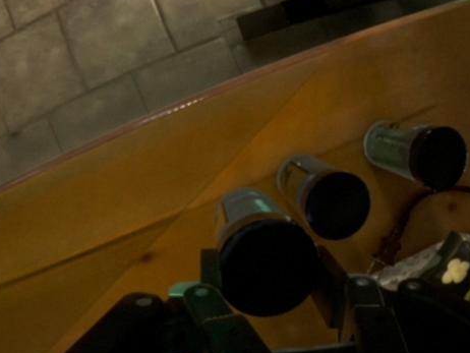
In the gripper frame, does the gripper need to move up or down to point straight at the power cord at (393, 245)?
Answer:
Down.
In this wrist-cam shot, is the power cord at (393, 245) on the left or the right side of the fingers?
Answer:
Right.
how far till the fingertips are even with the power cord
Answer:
13.0 cm.
